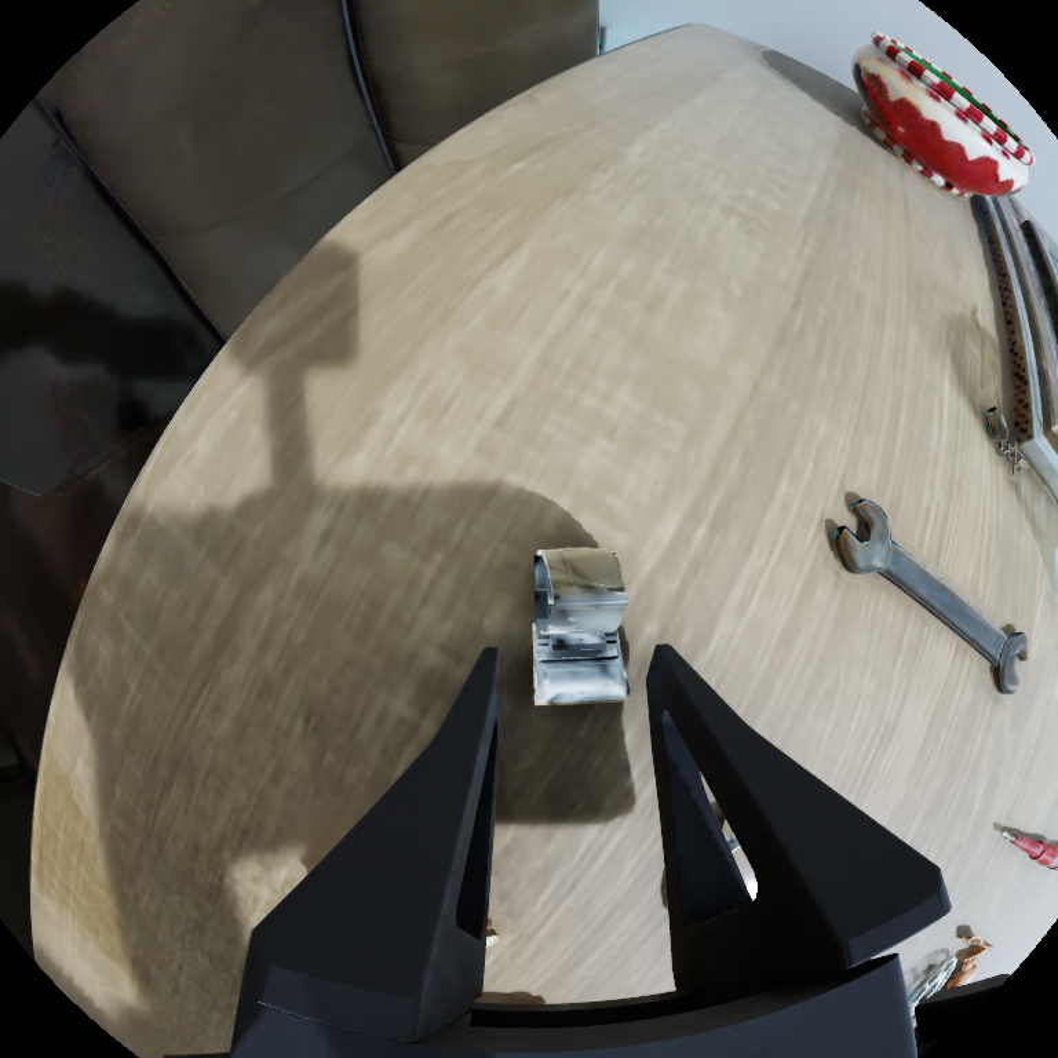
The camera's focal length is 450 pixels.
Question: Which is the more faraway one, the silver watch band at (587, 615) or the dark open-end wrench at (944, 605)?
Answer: the dark open-end wrench

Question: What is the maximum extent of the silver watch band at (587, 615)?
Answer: 3.5cm

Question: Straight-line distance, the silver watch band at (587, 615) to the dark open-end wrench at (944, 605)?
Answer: 13.8cm

